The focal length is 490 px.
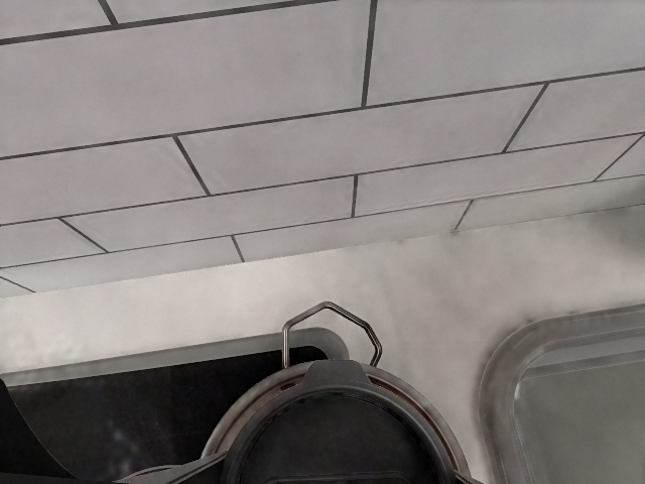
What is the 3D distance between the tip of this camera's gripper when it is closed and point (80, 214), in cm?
11.6

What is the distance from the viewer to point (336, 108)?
5.08 inches

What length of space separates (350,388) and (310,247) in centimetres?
9.6

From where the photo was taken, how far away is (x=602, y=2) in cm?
10.7

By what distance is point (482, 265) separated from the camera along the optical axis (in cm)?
23.0

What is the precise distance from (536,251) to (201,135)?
17.0cm

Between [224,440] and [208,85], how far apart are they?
0.122m

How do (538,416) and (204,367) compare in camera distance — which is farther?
(538,416)

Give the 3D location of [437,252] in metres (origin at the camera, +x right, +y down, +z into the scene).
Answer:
(0.054, 0.005, 0.233)

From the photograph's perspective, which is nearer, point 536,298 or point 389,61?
point 389,61

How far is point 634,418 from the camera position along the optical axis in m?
0.265

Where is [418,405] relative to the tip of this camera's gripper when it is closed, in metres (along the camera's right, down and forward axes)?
(0.031, -0.011, 0.027)

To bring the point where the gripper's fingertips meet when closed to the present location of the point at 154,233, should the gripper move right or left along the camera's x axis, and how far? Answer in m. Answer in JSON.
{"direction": "left", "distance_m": 0.067}

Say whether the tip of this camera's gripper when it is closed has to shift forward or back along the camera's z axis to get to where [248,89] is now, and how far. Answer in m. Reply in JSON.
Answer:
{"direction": "back", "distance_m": 0.033}

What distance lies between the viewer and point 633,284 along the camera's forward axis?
225mm

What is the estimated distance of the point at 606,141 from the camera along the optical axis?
0.559 feet

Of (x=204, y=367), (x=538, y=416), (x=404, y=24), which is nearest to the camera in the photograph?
(x=404, y=24)

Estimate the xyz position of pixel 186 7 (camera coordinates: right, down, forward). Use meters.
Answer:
(-0.025, -0.044, 0.092)

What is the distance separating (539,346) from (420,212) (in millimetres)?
77

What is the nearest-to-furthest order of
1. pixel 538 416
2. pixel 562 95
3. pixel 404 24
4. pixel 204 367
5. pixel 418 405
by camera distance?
pixel 404 24 → pixel 562 95 → pixel 418 405 → pixel 204 367 → pixel 538 416

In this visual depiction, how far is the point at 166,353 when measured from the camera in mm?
215

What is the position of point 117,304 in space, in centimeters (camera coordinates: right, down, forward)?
(-9.5, 2.9, 22.7)

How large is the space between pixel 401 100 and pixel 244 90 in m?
0.042

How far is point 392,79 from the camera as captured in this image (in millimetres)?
121

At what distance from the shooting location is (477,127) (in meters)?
0.149

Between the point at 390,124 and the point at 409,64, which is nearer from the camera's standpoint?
the point at 409,64
